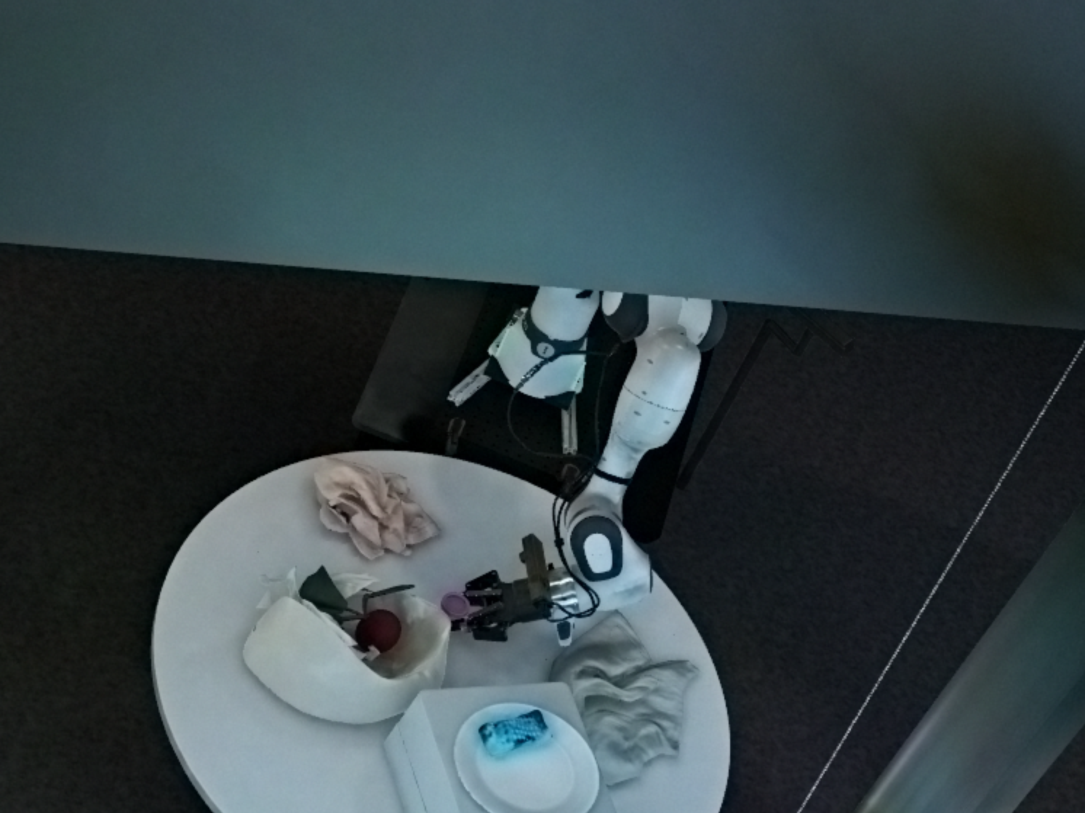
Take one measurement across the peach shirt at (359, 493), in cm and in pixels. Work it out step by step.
True span ≈ 19.6 cm
Edge pixels: (336, 458), (398, 552)
Span in the image = √((398 - 336)² + (552 - 458)²) = 113 px
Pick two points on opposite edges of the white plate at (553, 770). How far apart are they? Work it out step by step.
True span ≈ 23.8 cm
Edge pixels: (458, 731), (594, 800)
Span in the image = √((594 - 458)² + (800 - 731)²) = 153 px
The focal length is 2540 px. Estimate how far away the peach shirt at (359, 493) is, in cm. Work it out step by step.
Depth = focal length × true span / span in the image = 2540 × 19.6 / 113 = 440.6 cm
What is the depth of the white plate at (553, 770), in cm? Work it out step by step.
Depth = focal length × true span / span in the image = 2540 × 23.8 / 153 = 395.1 cm
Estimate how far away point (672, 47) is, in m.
2.709
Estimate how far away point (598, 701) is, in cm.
428.9
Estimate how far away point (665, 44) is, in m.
2.708
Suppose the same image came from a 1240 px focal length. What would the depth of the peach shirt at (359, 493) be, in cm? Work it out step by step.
Depth = focal length × true span / span in the image = 1240 × 19.6 / 113 = 215.1 cm
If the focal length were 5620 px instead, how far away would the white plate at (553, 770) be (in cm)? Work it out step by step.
Depth = focal length × true span / span in the image = 5620 × 23.8 / 153 = 874.2 cm
